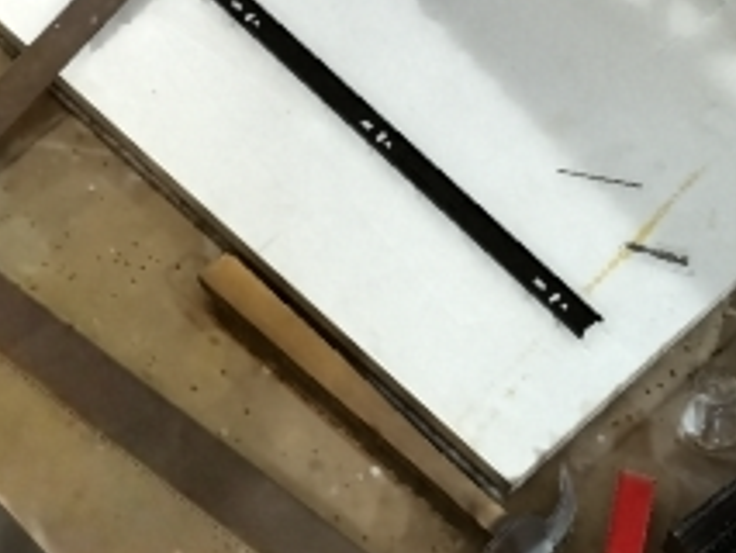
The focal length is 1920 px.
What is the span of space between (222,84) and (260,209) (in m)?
0.123

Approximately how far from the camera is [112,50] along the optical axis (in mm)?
1578

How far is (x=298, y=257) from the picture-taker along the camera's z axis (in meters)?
1.485

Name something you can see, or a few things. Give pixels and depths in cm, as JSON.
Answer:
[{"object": "large white panel", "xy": [665, 53], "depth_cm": 159.2}]

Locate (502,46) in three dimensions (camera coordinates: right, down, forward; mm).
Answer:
(108, -187, 1591)

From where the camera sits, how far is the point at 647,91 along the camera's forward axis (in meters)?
1.573

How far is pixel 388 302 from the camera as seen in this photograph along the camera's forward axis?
146.8cm

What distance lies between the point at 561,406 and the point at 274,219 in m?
0.266

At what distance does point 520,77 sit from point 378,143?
0.431 feet

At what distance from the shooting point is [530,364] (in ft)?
4.745

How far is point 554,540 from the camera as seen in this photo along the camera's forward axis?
137.0 centimetres

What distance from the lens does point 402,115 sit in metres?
1.554

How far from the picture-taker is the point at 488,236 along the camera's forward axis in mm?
1499

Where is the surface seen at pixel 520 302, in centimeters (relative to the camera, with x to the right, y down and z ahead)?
(11.4, 2.0, 147.2)
